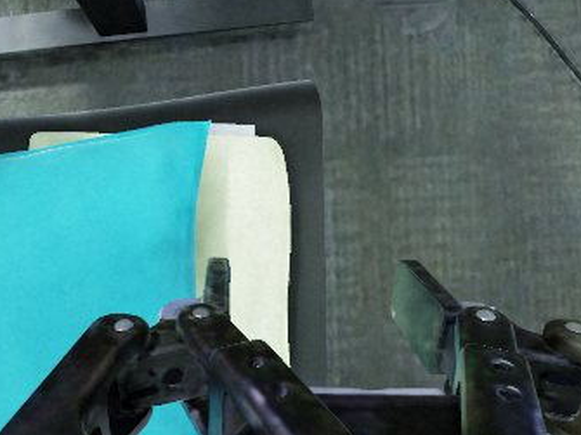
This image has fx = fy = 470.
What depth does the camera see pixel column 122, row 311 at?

Pixel column 122, row 311 sits about 0.271 m away.

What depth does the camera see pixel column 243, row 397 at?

Pixel column 243, row 397 sits about 0.082 m away.

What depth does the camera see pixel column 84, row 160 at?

Pixel column 84, row 160 sits about 0.283 m away.

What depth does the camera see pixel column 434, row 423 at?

Pixel column 434, row 423 sits about 0.088 m away.

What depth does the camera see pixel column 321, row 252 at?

Pixel column 321, row 252 sits about 0.383 m away.

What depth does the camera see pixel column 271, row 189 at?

Pixel column 271, row 189 sits about 0.359 m away.

